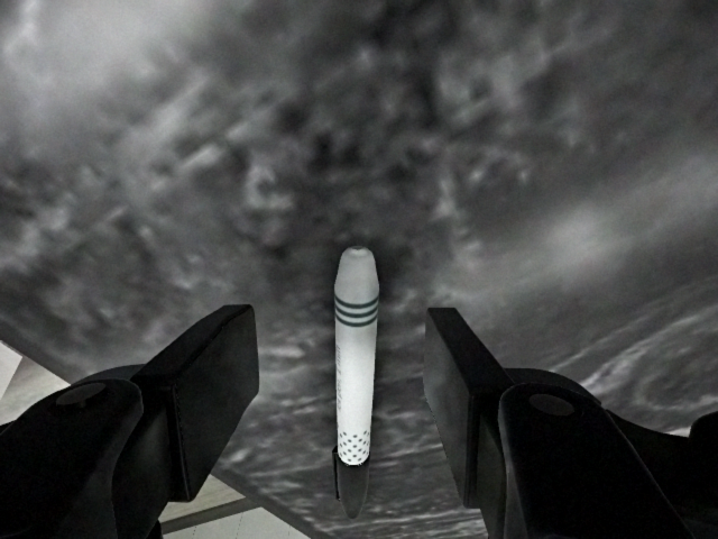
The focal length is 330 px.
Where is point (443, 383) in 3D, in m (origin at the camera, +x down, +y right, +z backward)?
(0.023, 0.017, -0.067)

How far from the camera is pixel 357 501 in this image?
13.8 cm

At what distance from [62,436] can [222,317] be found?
0.037 meters

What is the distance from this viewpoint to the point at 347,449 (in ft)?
0.388

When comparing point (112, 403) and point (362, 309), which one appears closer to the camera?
point (112, 403)

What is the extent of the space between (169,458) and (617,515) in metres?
0.055

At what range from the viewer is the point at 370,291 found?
0.083 meters

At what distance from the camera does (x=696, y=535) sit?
0.033 metres

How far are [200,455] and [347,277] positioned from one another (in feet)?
0.149

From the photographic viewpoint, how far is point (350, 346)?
0.299ft

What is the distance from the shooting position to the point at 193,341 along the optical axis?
6.0 cm

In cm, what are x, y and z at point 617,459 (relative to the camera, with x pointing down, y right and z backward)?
(1.8, 2.4, -3.1)

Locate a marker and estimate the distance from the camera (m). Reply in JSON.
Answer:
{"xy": [358, 332], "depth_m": 0.088}

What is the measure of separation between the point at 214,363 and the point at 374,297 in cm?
3.9

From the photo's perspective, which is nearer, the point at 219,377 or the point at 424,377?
the point at 219,377

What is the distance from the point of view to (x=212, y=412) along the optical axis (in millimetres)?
60

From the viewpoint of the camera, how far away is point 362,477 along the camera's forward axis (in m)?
0.129

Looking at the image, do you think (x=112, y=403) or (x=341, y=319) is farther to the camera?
(x=341, y=319)
